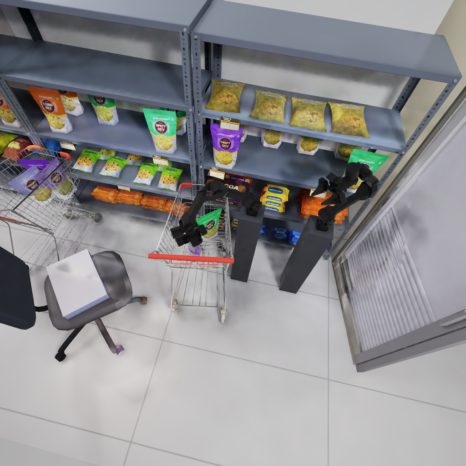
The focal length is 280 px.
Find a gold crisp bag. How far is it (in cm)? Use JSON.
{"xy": [269, 106], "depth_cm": 155.3}
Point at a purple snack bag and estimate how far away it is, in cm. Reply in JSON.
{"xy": [225, 146], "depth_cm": 170.8}
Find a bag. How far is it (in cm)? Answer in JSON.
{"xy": [56, 114], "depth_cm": 181.2}
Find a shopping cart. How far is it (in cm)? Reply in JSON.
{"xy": [96, 220], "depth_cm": 252.8}
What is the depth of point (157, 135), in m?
1.77
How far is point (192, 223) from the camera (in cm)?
148.3
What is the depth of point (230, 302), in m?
2.25
